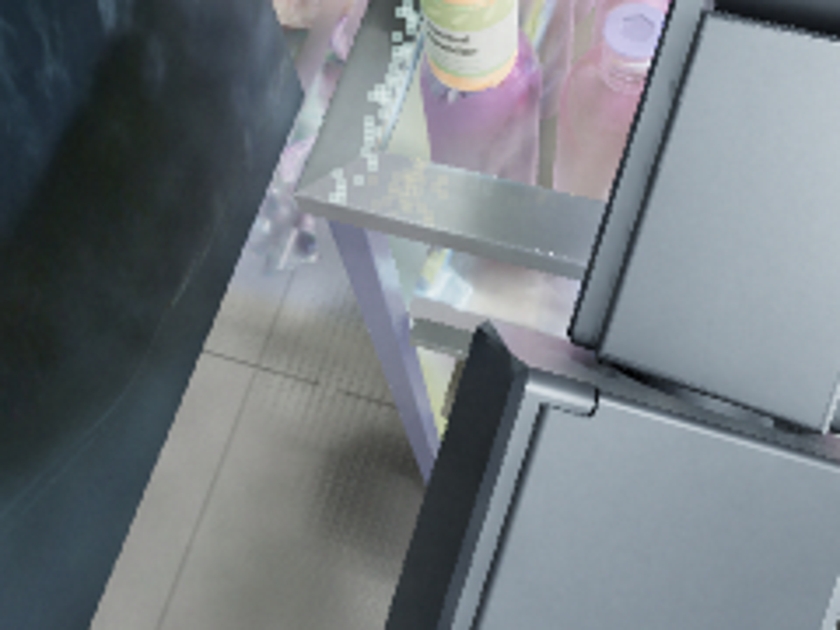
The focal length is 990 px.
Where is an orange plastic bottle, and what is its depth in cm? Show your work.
Location: (453, 5)
Edge pixels: (420, 12), (518, 12)
Apparent size = 518 - 420 = 98 px
Physical size ~ 4.8 cm
Distance = focal length * physical size / apparent size = 990 * 4.8 / 98 = 48.5 cm
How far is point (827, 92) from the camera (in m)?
0.256
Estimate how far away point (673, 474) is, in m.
0.247
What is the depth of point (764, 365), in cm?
25.8
